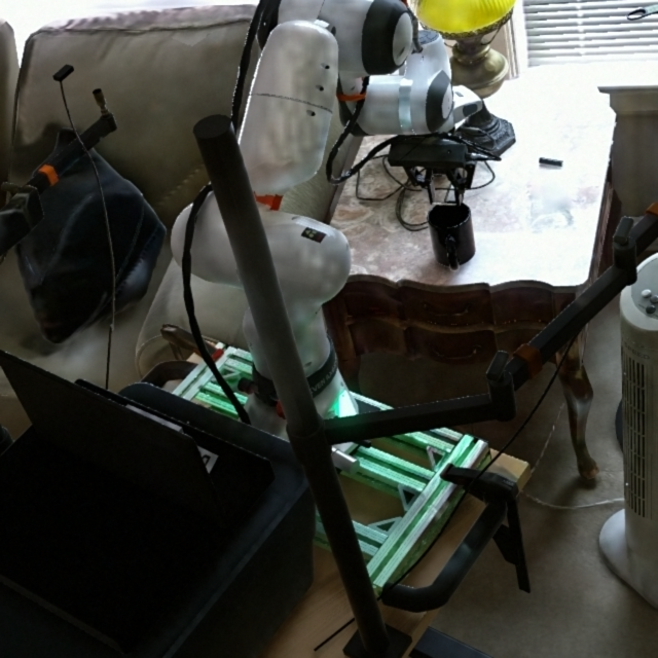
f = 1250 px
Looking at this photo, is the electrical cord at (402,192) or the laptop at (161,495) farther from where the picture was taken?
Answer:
the electrical cord
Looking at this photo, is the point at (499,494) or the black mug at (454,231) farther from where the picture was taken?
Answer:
the black mug at (454,231)
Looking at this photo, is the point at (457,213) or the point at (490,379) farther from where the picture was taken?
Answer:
the point at (457,213)
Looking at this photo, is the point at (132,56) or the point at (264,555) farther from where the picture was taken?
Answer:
the point at (132,56)
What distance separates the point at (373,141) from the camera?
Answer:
8.9 ft
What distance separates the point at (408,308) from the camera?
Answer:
8.0 ft
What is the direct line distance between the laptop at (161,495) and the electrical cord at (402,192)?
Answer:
3.8 ft
